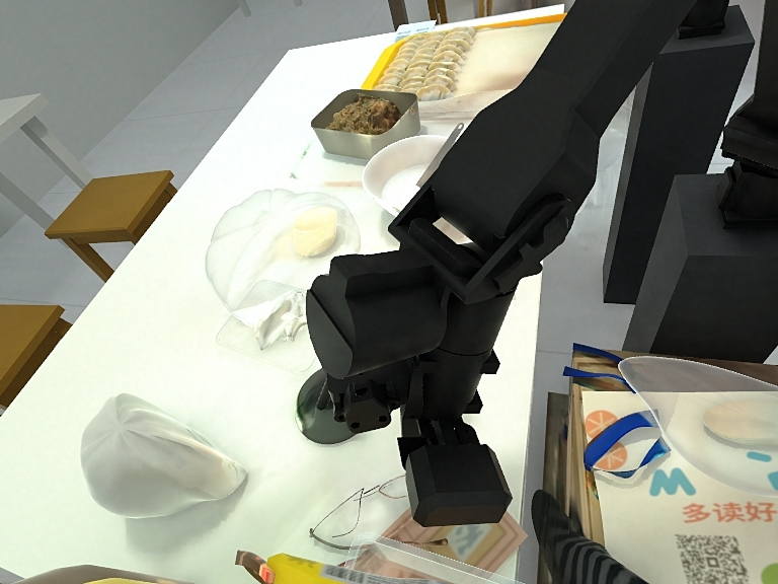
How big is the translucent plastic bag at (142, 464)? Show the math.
Real size ~ 12.9 cm
Edge pixels: (85, 427), (199, 501)
Apparent size = sqrt((199 - 85)**2 + (501 - 427)**2) = 136 px
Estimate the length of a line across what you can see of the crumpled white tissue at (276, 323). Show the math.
Real size ~ 5.0 cm
Edge pixels: (268, 306), (284, 341)
Apparent size = sqrt((284 - 268)**2 + (341 - 306)**2) = 38 px
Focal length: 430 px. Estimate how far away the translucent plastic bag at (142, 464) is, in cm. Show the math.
Depth = focal length * real size / apparent size = 430 * 12.9 / 136 = 40.8 cm
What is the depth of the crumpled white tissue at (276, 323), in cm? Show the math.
Depth = focal length * real size / apparent size = 430 * 5.0 / 38 = 56.6 cm
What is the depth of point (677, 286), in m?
0.53
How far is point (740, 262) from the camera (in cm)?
47.9
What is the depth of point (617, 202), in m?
1.11
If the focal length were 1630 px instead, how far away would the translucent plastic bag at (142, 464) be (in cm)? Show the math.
Depth = focal length * real size / apparent size = 1630 * 12.9 / 136 = 154.6 cm
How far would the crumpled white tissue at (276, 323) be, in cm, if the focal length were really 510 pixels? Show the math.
Depth = focal length * real size / apparent size = 510 * 5.0 / 38 = 67.1 cm
